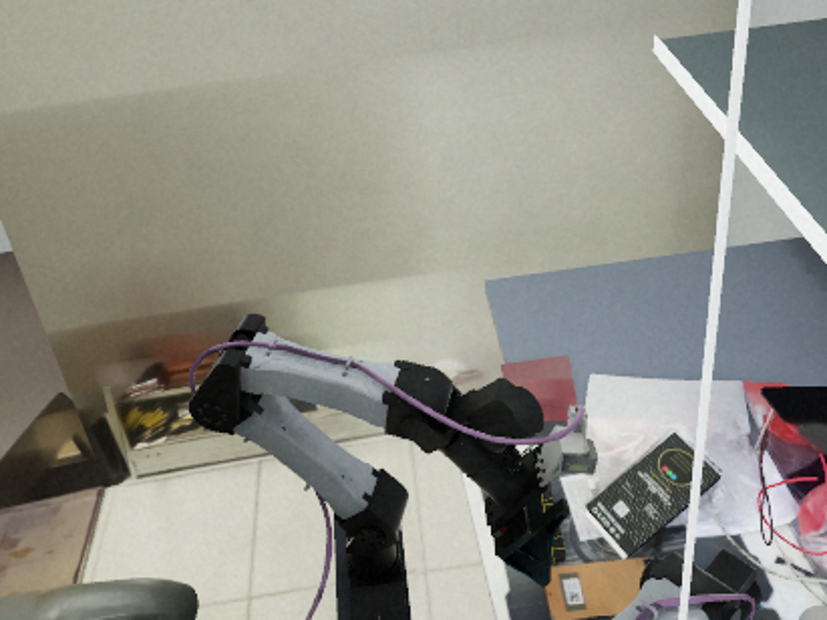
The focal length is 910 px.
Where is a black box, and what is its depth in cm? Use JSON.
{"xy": [654, 492], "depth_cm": 127.7}
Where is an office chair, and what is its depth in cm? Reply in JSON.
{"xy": [107, 604], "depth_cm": 138.7}
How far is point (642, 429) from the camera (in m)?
1.368
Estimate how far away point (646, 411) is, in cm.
140.7
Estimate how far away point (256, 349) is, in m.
1.076
